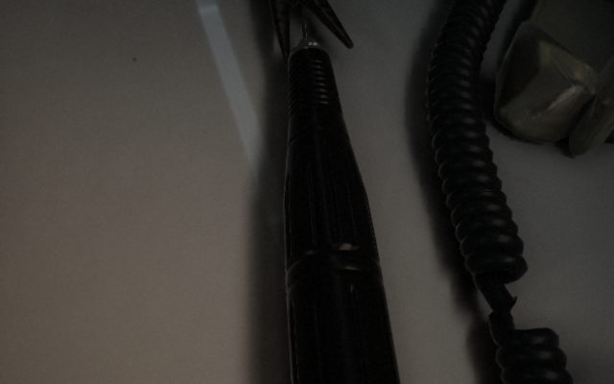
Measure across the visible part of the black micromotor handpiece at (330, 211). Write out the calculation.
Physical size ≈ 2.1 cm
Endpoints: (283, 214), (370, 209)
Size in pixels = √((370 - 283)² + (214 - 209)²) = 87 px
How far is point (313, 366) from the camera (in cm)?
13.4
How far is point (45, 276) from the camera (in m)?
0.165
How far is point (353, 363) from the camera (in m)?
0.132
